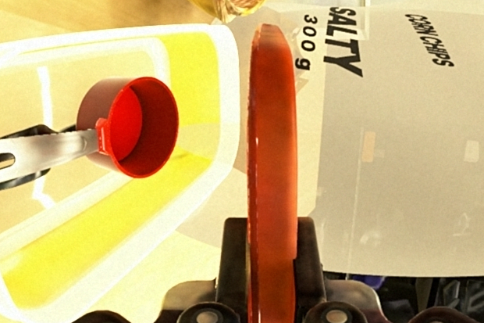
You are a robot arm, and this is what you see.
Q1. With depth held fixed, what translation aligns the gripper with the small red measuring cup located at column 119, row 113? No need to be exact.
A1. 0.09 meters to the left and 0.00 meters up to line up with the small red measuring cup located at column 119, row 113.

Q2. The small red measuring cup located at column 119, row 113 — depth? No need to be exact.
A2. That's 0.25 meters.

